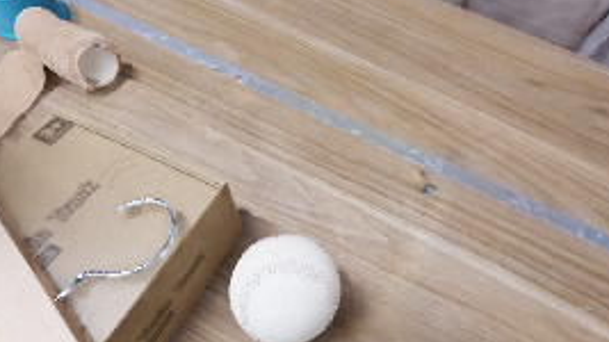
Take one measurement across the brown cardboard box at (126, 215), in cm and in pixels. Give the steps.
Physical span ~ 17.3 cm
Endpoints: (57, 109), (189, 311)
Span in the image = sqrt((189 - 57)**2 + (311 - 109)**2) = 241 px
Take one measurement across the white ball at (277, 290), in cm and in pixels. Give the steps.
Physical span ~ 6.7 cm
Endpoints: (230, 290), (339, 290)
Span in the image = 339 - 230 = 109 px
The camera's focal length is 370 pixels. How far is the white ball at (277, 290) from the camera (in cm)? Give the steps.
Distance = focal length * physical span / span in the image = 370 * 6.7 / 109 = 22.7 cm
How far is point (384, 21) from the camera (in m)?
0.463
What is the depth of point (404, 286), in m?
0.298
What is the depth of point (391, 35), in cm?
45.1
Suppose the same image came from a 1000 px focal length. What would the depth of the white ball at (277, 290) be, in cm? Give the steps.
Distance = focal length * physical span / span in the image = 1000 * 6.7 / 109 = 61.5 cm
